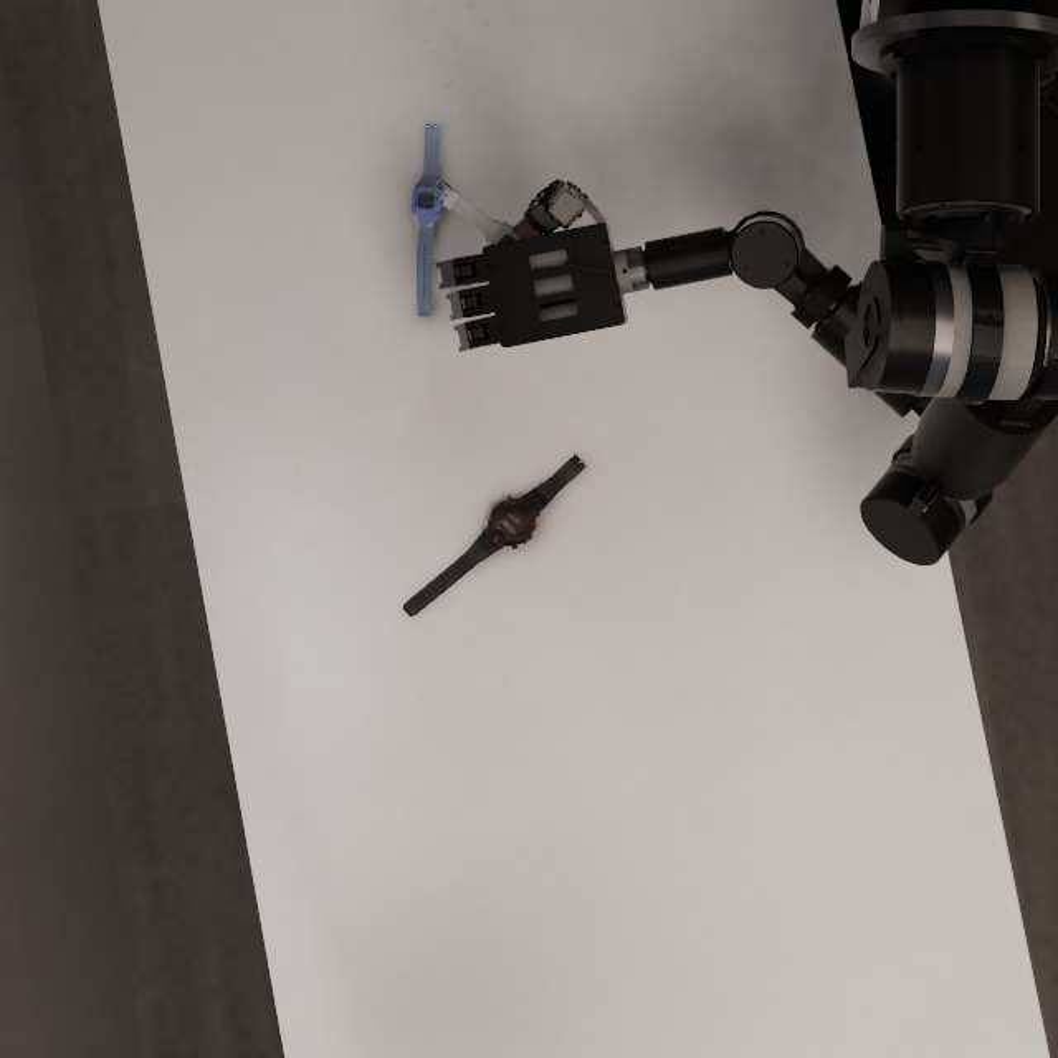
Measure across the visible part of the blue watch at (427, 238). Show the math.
True size ≈ 21.6 cm
Opposite edges: (427, 124), (427, 316)
Size in pixels = 316 - 124 = 192 px
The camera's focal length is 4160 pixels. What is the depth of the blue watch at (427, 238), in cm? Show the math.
Distance from the camera = focal length × true size / size in pixels = 4160 × 21.6 / 192 = 468.0 cm
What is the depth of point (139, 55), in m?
4.59
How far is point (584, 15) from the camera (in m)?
4.58
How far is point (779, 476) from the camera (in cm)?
449.9
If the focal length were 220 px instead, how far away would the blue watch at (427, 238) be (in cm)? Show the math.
Distance from the camera = focal length × true size / size in pixels = 220 × 21.6 / 192 = 24.8 cm
